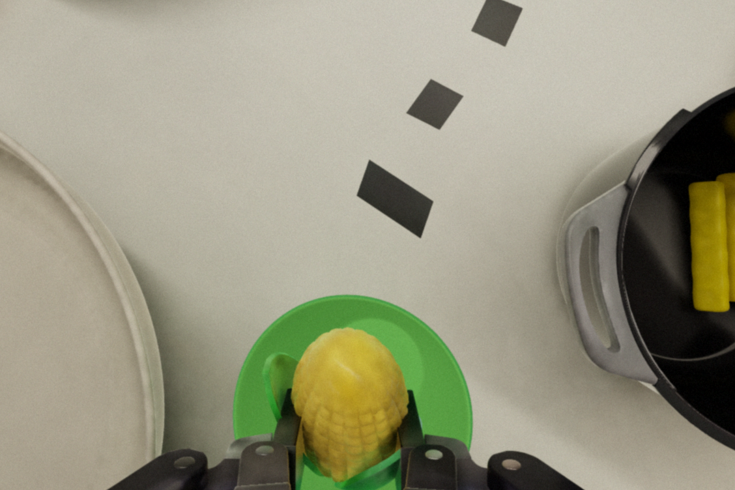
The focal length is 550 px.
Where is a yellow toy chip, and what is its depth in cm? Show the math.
Location: (705, 287)
Opposite edges: (706, 181), (711, 311)
Size in the image = sqrt((711 - 706)^2 + (311 - 181)^2) = 130 px
True size: about 5.4 cm
Distance from the camera = focal length * true size / size in the image = 550 * 5.4 / 130 = 22.8 cm
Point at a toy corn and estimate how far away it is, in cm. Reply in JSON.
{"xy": [344, 432], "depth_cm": 14.7}
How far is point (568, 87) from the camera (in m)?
0.255
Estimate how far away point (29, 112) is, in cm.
28.8
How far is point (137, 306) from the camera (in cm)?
20.3
